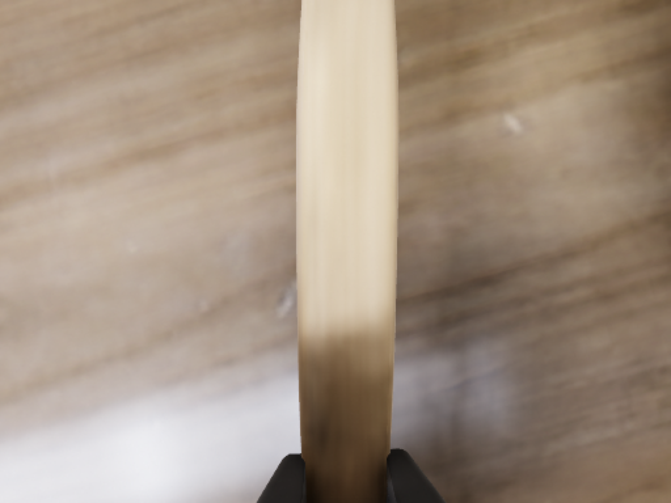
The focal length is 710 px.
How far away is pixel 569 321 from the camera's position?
168 mm

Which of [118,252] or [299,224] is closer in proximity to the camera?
[299,224]

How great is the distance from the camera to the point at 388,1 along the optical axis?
0.328 feet

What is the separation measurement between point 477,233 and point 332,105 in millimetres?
78

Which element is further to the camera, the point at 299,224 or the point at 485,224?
the point at 485,224

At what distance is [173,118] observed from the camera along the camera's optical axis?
16.7 cm

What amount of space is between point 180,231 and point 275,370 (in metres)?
0.040

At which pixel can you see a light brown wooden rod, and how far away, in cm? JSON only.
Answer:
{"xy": [328, 305], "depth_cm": 10.0}

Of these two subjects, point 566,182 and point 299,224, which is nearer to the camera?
point 299,224

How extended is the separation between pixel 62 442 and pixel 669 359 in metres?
0.145

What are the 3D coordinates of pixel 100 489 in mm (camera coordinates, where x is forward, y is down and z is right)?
(169, 56, -56)

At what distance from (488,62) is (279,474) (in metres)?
0.111

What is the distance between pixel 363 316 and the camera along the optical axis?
3.94 inches

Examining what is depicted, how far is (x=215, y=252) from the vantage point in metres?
0.167

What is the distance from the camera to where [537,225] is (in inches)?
6.59

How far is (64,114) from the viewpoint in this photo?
16.7cm

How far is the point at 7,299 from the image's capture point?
0.168 m

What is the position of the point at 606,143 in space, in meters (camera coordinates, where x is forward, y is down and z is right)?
(0.167, -0.025, 0.064)
